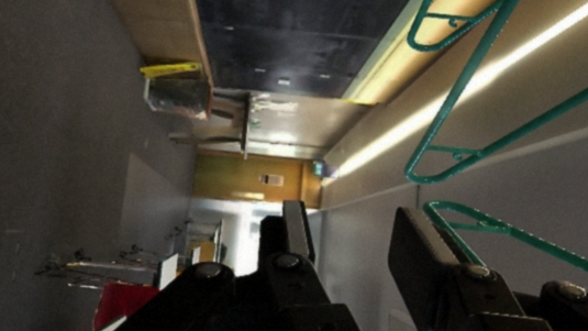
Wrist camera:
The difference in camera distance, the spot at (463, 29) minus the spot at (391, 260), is 16.1 inches.
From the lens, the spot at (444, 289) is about 5.1 inches away.
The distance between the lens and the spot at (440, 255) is 5.4 inches.
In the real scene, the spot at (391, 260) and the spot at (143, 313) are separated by 3.6 inches, point to point.
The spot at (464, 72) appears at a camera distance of 15.8 inches.
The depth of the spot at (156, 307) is 4.0 inches.
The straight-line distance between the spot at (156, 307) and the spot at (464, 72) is 13.8 inches.
